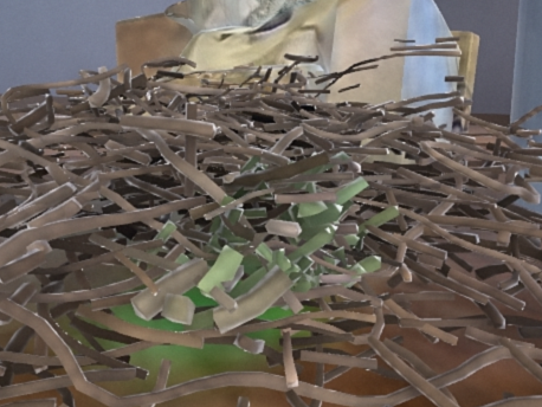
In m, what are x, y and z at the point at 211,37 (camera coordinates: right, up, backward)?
(-0.095, 0.266, -0.608)

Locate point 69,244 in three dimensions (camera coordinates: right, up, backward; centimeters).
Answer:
(-6.0, -1.2, -11.7)

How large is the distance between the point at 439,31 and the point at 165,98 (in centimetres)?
49.0

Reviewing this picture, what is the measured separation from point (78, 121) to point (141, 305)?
0.395 feet

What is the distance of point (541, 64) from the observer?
28.8cm

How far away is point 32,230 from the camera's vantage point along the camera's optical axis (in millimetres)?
93

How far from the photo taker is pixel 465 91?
0.708m

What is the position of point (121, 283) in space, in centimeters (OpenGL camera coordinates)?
(-4.1, -2.2, -10.8)

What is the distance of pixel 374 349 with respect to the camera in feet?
0.359

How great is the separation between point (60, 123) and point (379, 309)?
0.183m

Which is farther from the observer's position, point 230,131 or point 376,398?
point 230,131

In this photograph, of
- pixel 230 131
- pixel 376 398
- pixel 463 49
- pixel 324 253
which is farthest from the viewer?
pixel 463 49

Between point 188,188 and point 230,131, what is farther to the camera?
point 230,131

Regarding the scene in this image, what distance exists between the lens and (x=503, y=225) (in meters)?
0.139

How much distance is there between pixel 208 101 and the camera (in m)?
0.221

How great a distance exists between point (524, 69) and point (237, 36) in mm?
405

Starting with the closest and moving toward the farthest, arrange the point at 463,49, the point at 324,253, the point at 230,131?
1. the point at 324,253
2. the point at 230,131
3. the point at 463,49

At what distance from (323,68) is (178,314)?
48.4 cm

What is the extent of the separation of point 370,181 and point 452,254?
5.4 cm

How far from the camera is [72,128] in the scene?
0.527 feet

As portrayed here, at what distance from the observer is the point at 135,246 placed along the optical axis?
0.111 meters

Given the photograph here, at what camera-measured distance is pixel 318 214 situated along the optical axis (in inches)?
5.24
